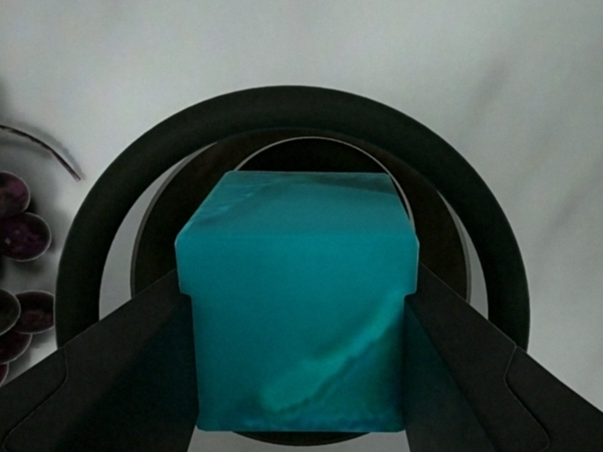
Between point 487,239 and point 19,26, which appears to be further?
point 19,26

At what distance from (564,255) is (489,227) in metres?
0.126

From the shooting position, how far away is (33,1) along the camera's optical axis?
0.567 ft

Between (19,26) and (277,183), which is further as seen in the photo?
(19,26)

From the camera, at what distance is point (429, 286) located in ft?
0.230

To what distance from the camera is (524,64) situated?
0.164m

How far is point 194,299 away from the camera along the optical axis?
0.070m

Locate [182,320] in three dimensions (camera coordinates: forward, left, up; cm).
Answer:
(6.8, 1.8, -1.5)

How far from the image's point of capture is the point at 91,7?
17.2cm

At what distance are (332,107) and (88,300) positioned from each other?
58 mm

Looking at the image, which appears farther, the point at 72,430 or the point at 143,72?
the point at 143,72

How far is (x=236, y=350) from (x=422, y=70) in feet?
0.453

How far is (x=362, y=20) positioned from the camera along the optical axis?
0.543 feet

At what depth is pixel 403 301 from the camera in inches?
2.68

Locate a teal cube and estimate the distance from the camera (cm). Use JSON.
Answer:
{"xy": [328, 267], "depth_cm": 6.7}

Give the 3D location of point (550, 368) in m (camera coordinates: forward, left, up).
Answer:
(0.183, -0.109, -0.062)

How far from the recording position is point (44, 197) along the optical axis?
0.608ft
